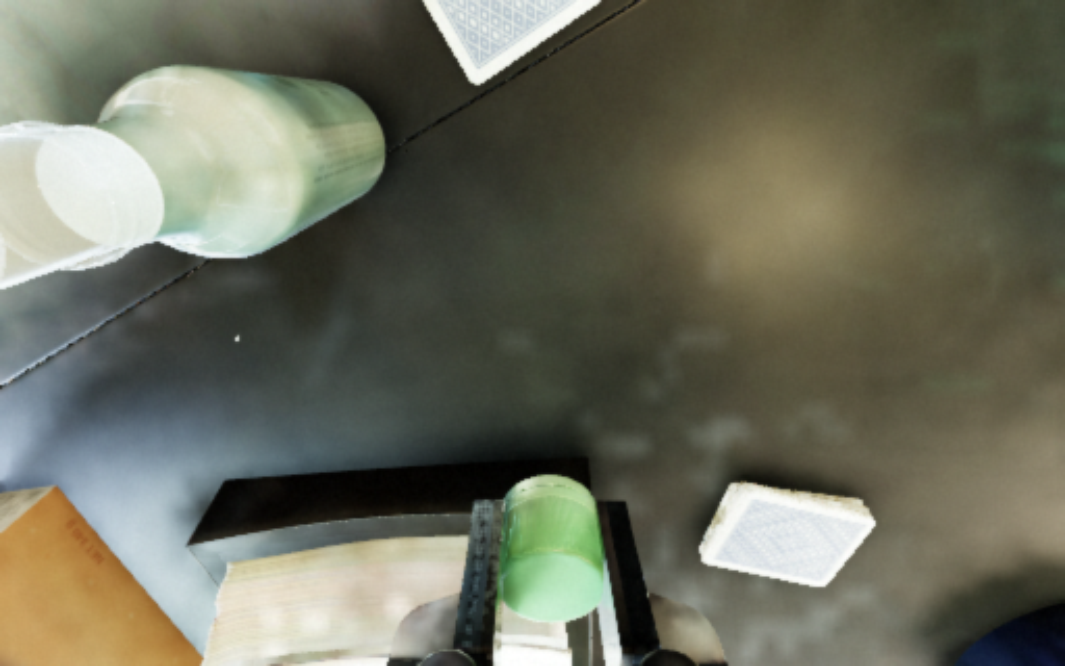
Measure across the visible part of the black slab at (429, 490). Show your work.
Actual span ≈ 21.9 cm
Endpoints: (187, 541), (587, 457)
Span in the image = sqrt((587 - 187)^2 + (541 - 457)^2) = 409 px
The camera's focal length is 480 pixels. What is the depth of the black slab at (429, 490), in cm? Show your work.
Distance = focal length * actual span / span in the image = 480 * 21.9 / 409 = 25.7 cm
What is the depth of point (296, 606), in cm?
24.0
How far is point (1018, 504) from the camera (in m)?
0.32
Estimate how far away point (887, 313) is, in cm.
25.5
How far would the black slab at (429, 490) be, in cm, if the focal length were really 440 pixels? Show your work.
Distance = focal length * actual span / span in the image = 440 * 21.9 / 409 = 23.6 cm
